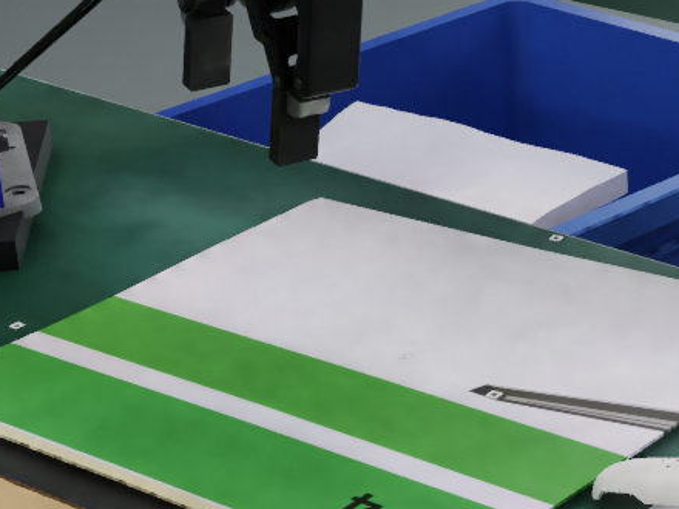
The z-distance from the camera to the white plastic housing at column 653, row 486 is 1.12 metres.
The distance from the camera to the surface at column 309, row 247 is 1.46 metres.
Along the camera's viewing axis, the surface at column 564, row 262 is 1.41 metres out.
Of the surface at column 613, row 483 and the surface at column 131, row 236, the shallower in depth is the surface at column 613, row 483.
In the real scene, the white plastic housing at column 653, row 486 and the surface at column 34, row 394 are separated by 0.35 metres, point to point.
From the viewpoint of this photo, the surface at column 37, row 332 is 1.38 metres away.
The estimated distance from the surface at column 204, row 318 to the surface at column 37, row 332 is 0.09 metres.
